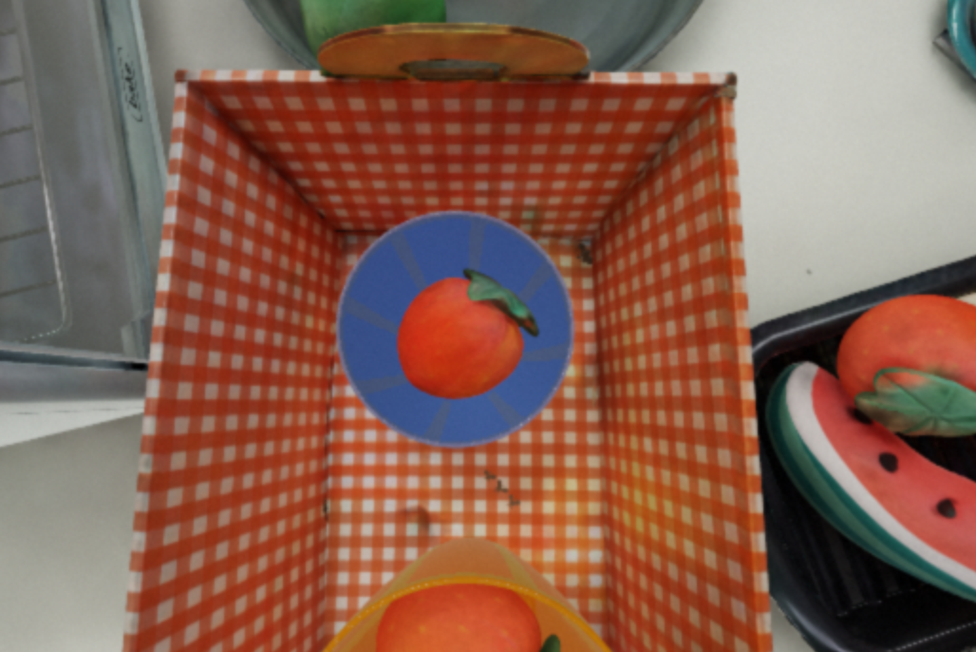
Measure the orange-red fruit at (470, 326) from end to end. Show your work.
Actual size ≈ 5.5 cm
Edge pixels: (413, 385), (509, 288)
Size in pixels = √((509 - 413)² + (385 - 288)²) = 136 px
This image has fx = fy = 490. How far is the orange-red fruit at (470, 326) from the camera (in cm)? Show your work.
Depth = focal length × actual size / size in pixels = 490 × 5.5 / 136 = 19.8 cm
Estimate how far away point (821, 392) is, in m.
0.21
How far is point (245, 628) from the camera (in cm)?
17.5
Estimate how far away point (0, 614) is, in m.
0.23
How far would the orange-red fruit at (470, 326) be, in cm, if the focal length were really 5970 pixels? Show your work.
Depth = focal length × actual size / size in pixels = 5970 × 5.5 / 136 = 241.4 cm
